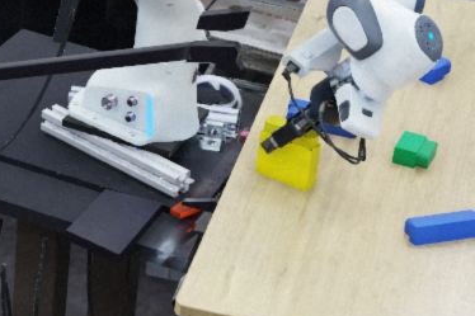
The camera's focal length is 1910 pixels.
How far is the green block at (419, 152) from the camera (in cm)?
312.1
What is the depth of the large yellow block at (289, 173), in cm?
313.1
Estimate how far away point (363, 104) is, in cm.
290.7
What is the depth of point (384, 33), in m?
2.84
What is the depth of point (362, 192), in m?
3.08
